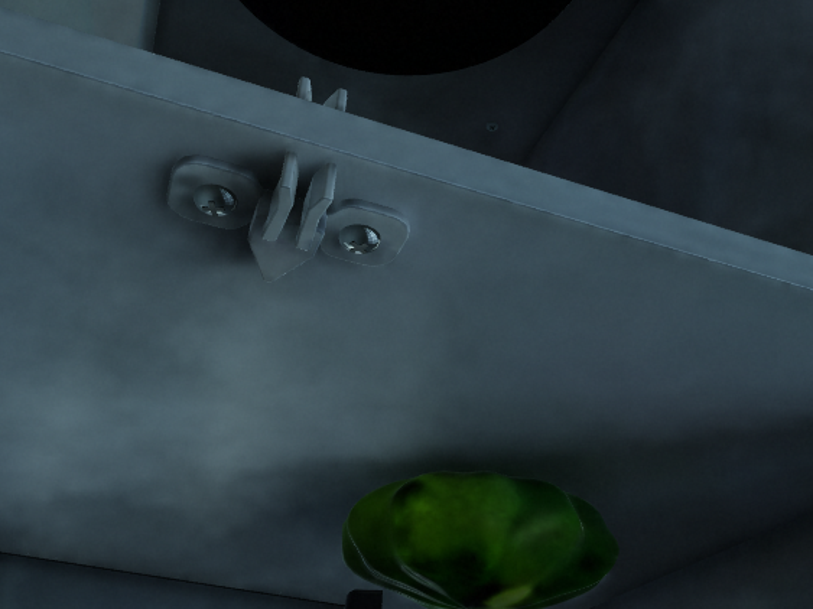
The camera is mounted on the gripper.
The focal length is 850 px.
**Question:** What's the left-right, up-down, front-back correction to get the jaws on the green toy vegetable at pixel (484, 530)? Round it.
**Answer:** left by 0.01 m, up by 0.00 m, forward by 0.05 m

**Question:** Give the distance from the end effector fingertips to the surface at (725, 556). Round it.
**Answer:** 0.15 m

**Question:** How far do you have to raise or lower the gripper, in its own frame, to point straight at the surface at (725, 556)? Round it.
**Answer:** down by 0.03 m

